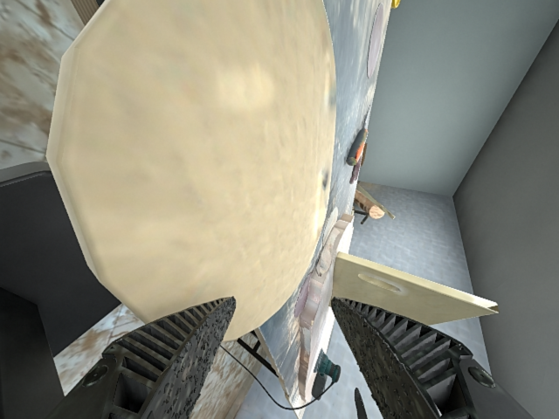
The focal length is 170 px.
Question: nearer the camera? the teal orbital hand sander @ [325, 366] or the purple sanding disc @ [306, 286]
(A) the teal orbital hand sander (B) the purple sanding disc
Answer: B

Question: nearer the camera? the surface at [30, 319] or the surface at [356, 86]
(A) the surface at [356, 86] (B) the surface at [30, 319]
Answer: A

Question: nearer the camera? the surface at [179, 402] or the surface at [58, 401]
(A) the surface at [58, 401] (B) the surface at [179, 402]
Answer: B

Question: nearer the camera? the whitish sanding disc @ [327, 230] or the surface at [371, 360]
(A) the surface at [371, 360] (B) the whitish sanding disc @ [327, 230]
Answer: A

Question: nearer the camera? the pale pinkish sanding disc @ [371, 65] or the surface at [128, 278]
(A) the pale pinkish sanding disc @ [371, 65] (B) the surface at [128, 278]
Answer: B

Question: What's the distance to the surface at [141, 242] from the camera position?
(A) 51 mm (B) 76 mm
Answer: B

